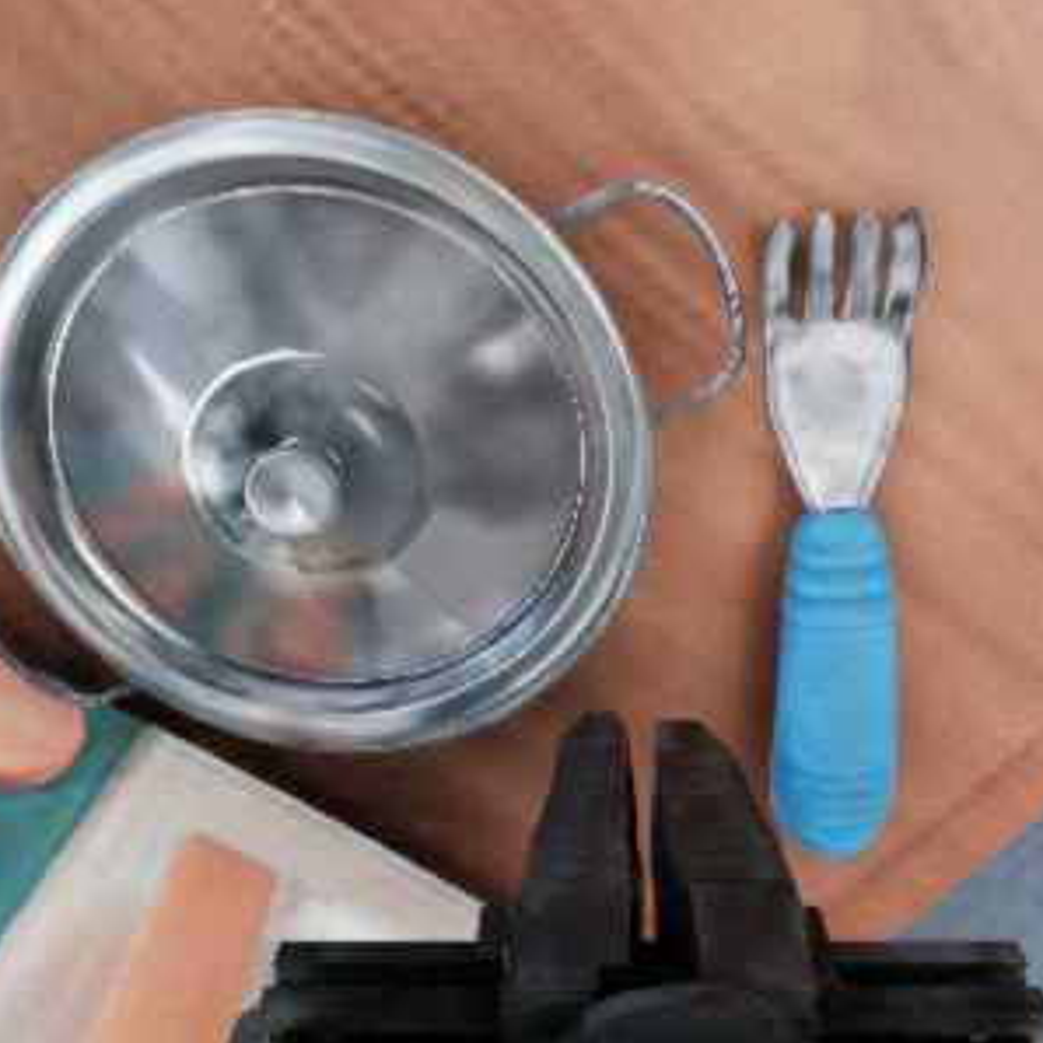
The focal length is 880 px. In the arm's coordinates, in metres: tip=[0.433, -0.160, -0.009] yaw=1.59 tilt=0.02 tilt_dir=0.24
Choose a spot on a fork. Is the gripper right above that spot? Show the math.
Fork: pixel (813, 386)
Spot straight below the gripper: (628, 678)
Gap right in the image ≈ 0.031 m
Gap up in the image ≈ 0.064 m
Image right, in the arm's axes = (cos(yaw), sin(yaw)) = (cos(1.59), sin(1.59)) = (-0.019, 1.000)
Image up, in the arm's axes = (-sin(yaw), cos(yaw)) = (-1.000, -0.019)
Move = gap right × image right + gap up × image up = 0.031 × (-0.019, 1.000) + 0.064 × (-1.000, -0.019) = (-0.065, 0.030) m
New position = tip + move = (0.433, -0.160) + (-0.065, 0.030) = (0.368, -0.130) m
Length of the move = √((-0.065)² + 0.030²) = 0.072 m
Lined up (within 0.02 m)? 0.072 ≥ 0.02, so no
